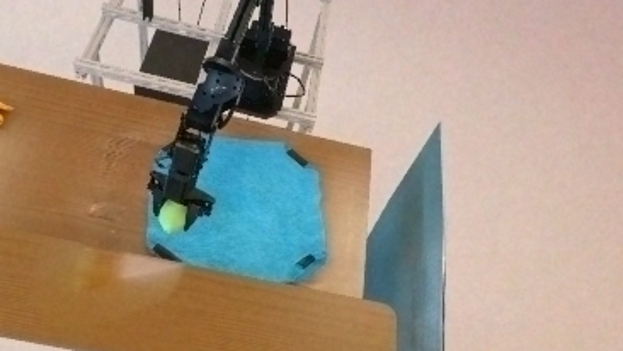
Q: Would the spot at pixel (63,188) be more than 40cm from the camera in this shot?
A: yes
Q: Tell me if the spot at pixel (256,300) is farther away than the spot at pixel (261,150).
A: no
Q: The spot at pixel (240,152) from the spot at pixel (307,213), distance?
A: 17cm
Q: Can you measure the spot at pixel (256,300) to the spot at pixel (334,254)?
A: 24cm
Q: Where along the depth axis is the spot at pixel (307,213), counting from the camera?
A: 89cm
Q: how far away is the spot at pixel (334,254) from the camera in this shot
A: 86cm
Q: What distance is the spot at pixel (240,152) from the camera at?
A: 94cm
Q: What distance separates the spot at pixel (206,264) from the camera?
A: 79cm
